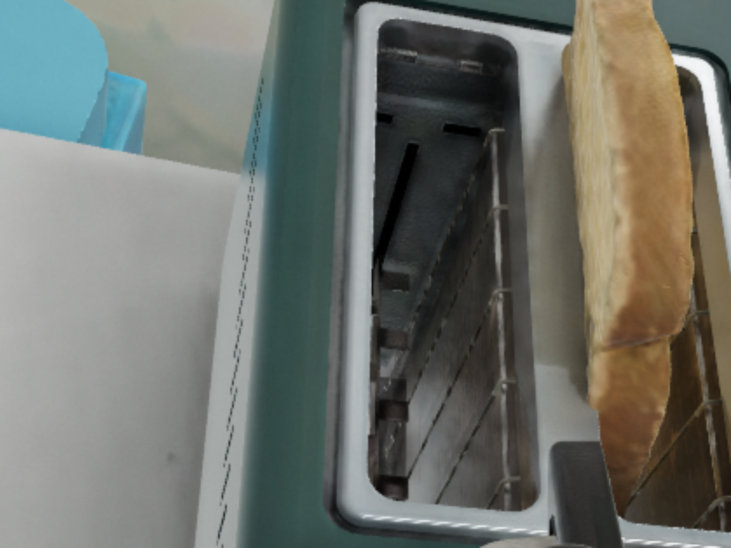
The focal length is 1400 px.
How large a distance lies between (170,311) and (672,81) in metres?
0.244

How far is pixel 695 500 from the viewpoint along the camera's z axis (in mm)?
323

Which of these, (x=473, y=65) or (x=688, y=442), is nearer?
(x=688, y=442)

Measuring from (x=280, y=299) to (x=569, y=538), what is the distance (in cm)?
13.1

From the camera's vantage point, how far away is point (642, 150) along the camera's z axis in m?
0.269

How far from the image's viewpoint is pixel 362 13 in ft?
1.128

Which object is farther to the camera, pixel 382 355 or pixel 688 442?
pixel 382 355

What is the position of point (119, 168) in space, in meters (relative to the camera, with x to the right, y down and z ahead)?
(-0.088, -0.037, 0.513)

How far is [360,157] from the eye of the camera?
12.44 inches

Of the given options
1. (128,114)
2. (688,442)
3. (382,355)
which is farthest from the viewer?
(128,114)

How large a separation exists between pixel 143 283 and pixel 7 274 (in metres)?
0.044

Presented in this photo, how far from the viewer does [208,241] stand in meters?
0.500

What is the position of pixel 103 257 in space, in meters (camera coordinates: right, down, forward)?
(-0.089, -0.005, 0.488)

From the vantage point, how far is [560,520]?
17.8cm

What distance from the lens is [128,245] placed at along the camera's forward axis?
1.618 feet

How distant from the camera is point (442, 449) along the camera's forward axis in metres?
0.387

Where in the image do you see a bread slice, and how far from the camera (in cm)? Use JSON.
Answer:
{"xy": [630, 72], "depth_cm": 27.9}

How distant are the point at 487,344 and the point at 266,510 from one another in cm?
10.1
